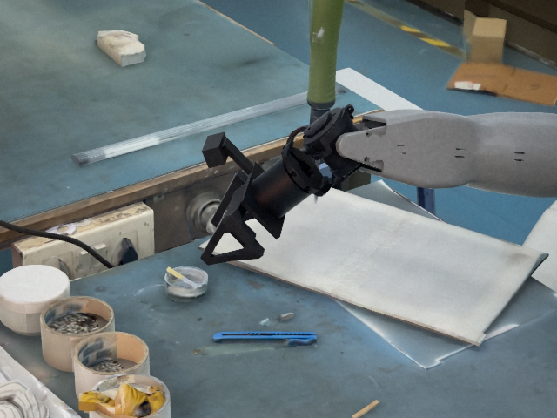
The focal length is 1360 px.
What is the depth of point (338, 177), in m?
1.634
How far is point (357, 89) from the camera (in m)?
2.911
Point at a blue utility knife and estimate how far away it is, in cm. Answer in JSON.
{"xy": [286, 340], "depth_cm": 166.3}
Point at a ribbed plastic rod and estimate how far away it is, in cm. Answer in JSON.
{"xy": [130, 143], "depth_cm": 210.8}
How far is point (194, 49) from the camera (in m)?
2.460
